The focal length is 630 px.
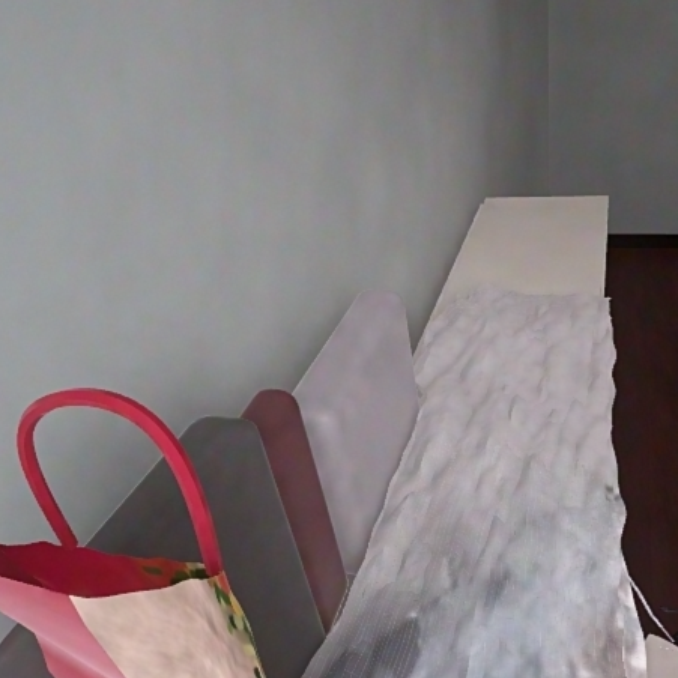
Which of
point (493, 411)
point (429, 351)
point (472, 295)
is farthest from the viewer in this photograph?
point (472, 295)

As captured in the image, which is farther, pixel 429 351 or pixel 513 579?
pixel 429 351

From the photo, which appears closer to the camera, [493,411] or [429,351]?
[493,411]

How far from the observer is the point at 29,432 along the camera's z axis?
241 mm

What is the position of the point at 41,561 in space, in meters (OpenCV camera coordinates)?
(-0.136, 0.102, 0.302)

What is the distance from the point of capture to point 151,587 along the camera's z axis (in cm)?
27.1

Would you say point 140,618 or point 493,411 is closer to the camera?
point 140,618

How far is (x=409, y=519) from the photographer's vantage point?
0.682 metres

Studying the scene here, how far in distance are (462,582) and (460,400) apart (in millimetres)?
260

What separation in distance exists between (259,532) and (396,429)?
0.290 metres

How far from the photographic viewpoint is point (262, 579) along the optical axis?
19.57 inches

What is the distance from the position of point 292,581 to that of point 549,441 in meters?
0.381

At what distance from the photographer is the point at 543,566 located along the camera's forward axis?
631 millimetres

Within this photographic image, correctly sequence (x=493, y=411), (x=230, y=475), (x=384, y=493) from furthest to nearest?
(x=493, y=411) → (x=384, y=493) → (x=230, y=475)

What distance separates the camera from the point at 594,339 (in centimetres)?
94.3

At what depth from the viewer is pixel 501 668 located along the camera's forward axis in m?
0.546

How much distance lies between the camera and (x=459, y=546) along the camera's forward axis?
25.18 inches

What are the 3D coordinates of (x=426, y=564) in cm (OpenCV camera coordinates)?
(8.8, 22.7, 63.7)

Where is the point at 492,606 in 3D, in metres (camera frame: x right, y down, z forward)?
(0.145, 0.253, 0.595)

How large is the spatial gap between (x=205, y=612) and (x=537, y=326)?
2.729ft

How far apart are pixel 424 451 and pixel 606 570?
229 mm

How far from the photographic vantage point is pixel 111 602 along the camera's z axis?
179mm

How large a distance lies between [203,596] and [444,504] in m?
0.514
